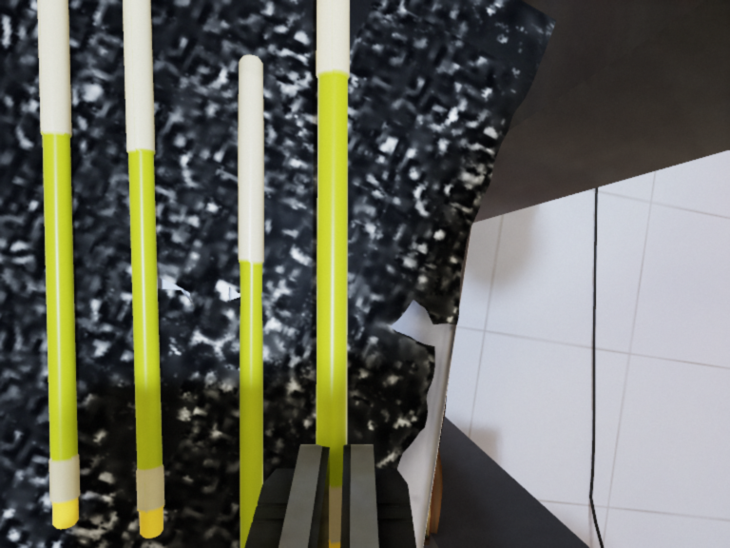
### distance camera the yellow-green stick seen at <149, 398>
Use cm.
15.5 centimetres

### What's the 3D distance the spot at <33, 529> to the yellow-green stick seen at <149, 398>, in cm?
5.2 centimetres

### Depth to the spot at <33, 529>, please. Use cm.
15.6 centimetres

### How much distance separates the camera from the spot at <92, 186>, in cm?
15.8 centimetres

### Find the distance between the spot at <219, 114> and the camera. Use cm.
16.3 centimetres

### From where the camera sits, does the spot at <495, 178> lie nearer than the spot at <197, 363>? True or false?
False

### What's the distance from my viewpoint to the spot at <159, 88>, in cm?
16.1 centimetres

